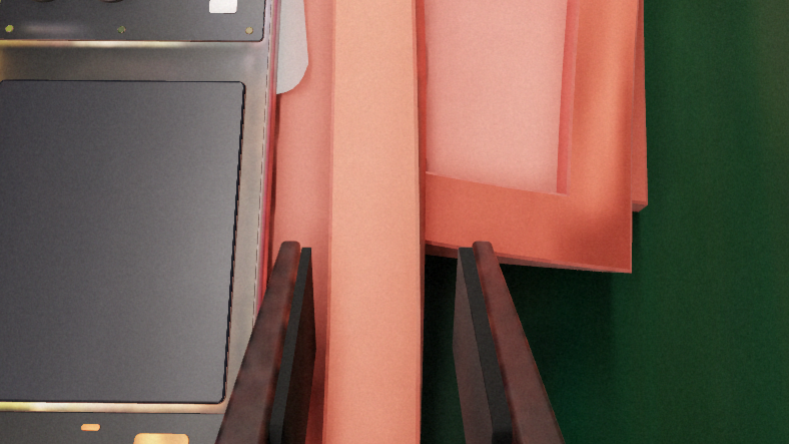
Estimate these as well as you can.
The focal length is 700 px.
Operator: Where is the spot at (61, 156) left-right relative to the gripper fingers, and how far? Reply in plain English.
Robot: The lateral move that lines the hand up with the spot at (61, 156) is 8.1cm to the left.
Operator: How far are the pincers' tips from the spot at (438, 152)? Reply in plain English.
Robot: The spot at (438, 152) sits 6.6cm from the gripper's fingertips.
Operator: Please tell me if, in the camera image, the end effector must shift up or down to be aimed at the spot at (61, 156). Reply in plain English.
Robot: In the gripper's camera frame, the direction toward the spot at (61, 156) is up.
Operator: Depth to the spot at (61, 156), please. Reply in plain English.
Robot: The estimated depth of the spot at (61, 156) from the camera is 17.5cm.
